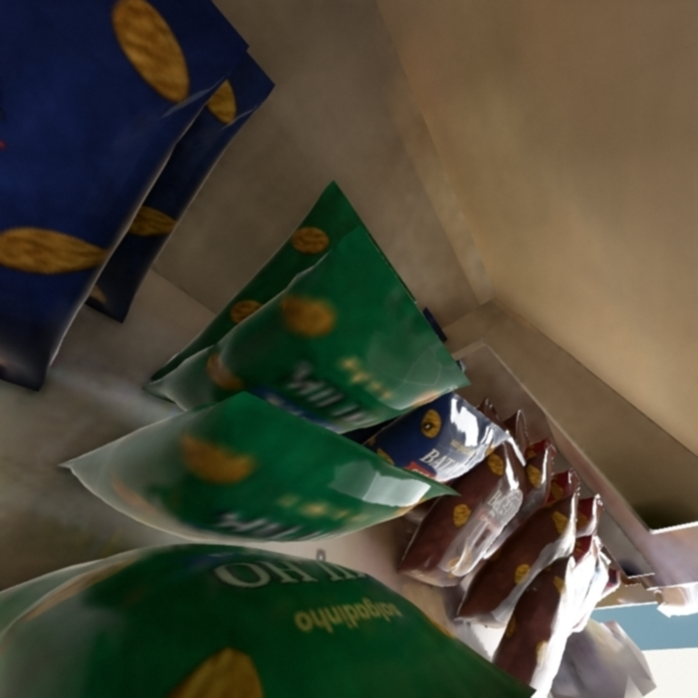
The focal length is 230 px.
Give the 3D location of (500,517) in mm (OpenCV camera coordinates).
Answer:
(246, 274, 376)

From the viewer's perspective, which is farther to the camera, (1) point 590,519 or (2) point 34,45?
(1) point 590,519

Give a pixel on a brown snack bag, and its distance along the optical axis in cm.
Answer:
(535, 663), 33.3 cm

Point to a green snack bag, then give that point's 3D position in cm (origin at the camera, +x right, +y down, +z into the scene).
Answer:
[345, 373], at (-0.2, 1.5, 14.0)

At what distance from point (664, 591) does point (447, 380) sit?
5.237 feet

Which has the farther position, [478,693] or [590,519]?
[590,519]

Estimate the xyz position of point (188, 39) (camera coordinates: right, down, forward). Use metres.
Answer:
(-0.071, -0.138, 0.103)

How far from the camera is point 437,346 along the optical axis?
154mm

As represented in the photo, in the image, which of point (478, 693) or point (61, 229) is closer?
point (478, 693)

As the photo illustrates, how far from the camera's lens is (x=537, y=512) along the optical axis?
386 mm

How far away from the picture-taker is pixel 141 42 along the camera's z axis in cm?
9.6

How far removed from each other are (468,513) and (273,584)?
37.9 centimetres

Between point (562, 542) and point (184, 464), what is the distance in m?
0.55

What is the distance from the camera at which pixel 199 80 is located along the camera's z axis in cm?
10.9

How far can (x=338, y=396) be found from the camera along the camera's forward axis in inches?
5.94

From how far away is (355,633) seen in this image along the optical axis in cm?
8.1

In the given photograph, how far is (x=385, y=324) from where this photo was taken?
13.3cm

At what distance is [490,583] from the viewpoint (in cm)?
38.8

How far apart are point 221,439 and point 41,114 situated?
14.5 centimetres
